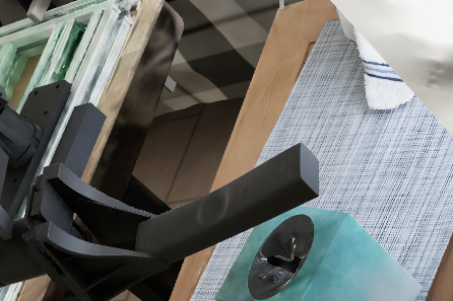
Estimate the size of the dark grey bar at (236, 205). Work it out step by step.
Real size ~ 18.1 cm
Edges: (144, 253), (318, 164)
Size in the image = sqrt((318 - 144)**2 + (253 - 164)**2) = 195 px
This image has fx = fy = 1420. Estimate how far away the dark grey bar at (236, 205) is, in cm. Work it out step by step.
Depth = focal length * real size / size in the image = 1420 * 18.1 / 195 = 131.8 cm
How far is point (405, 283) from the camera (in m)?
1.330
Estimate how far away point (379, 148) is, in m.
1.509
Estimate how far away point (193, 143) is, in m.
2.911
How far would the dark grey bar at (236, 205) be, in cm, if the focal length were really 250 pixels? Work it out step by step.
Depth = focal length * real size / size in the image = 250 * 18.1 / 195 = 23.2 cm
